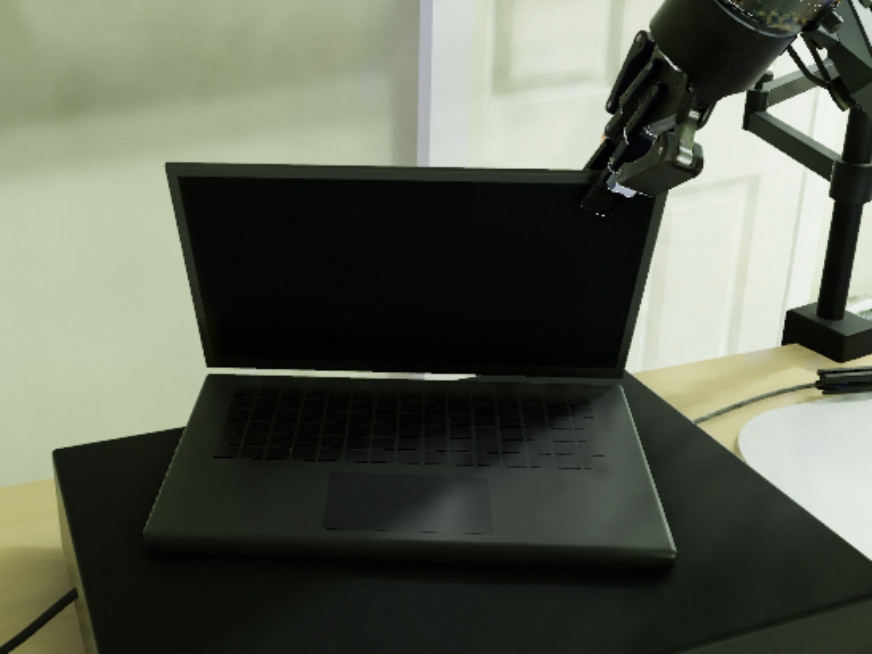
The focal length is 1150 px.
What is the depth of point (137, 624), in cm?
67.7
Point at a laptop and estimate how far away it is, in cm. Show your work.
Position in the image: (447, 231)
Opposite edges: (184, 262), (647, 275)
Size in pixels = √((647 - 184)² + (275 - 262)²) = 463 px
Real size ≈ 33.8 cm
Distance = focal length · real size / size in pixels = 1150 · 33.8 / 463 = 84.0 cm
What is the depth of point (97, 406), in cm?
172.7
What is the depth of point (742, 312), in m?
2.171
